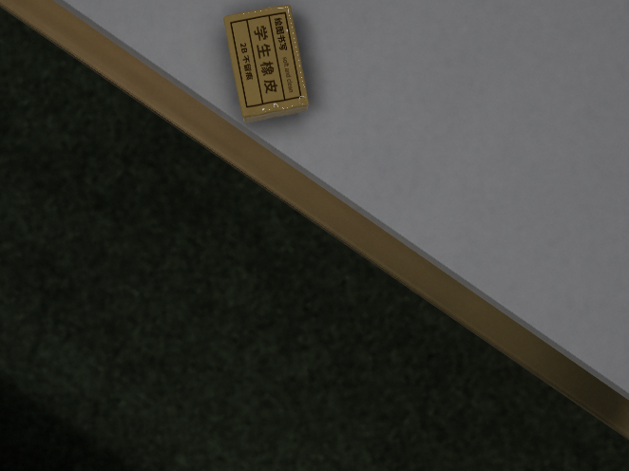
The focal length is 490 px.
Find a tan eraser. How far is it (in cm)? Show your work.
Pixel: (257, 65)
Endpoints: (255, 9), (277, 116)
Size in pixels = sqrt((277 - 255)**2 + (116 - 9)**2) = 109 px
Real size ~ 3.4 cm
Depth = focal length * real size / size in pixels = 490 * 3.4 / 109 = 15.3 cm
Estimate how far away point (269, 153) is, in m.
0.19
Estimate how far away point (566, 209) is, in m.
0.17
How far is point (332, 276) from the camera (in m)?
0.84
